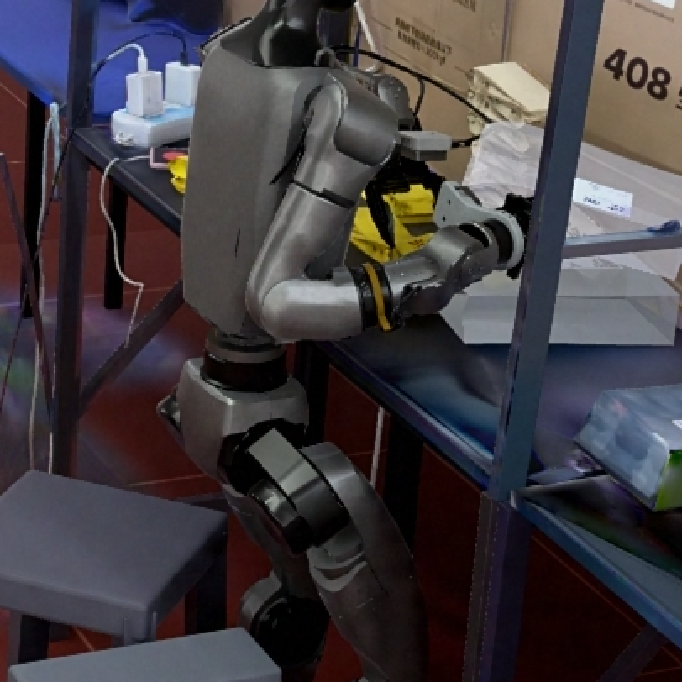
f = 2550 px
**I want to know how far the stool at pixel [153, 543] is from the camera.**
3.01m.

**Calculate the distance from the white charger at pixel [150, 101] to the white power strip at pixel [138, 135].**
0.05m.

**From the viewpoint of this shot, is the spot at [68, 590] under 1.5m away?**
No.

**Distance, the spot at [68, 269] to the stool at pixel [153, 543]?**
0.57m.

